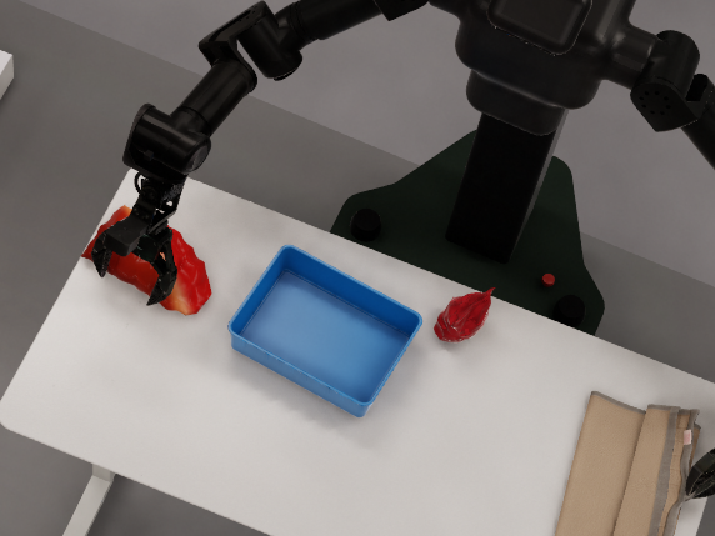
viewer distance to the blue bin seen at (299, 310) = 344 cm
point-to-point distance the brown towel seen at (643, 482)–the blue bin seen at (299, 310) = 68 cm
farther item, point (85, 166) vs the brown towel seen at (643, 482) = point (85, 166)
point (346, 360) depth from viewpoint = 340 cm
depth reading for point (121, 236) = 319 cm
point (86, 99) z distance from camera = 455 cm
